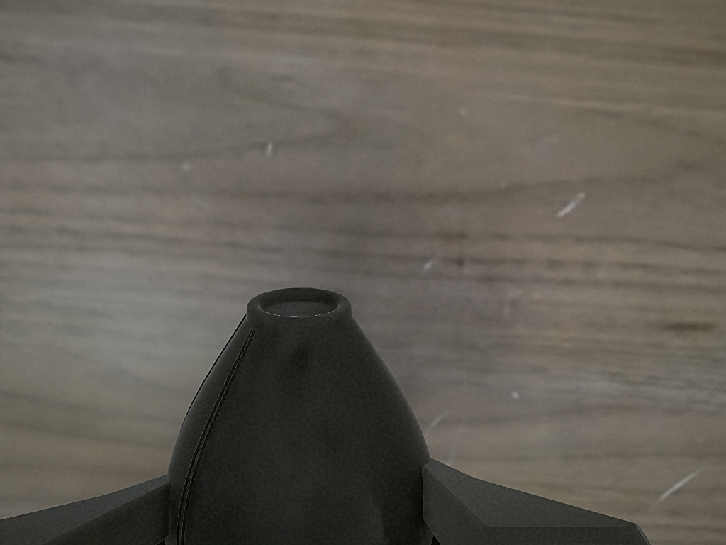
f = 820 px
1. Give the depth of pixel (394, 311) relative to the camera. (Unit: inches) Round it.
I'd estimate 9 in.
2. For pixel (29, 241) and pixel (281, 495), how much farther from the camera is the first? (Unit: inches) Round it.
3 in.
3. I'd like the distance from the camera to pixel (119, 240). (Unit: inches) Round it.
Estimated at 9 in.
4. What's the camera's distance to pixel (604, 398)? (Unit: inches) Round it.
Roughly 9 in from the viewpoint.
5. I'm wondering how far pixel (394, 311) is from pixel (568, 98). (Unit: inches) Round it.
My estimate is 3 in.
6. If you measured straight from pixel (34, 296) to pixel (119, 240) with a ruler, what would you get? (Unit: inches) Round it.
Somewhere around 1 in.
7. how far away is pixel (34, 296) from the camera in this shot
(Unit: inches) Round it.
About 9 in from the camera.
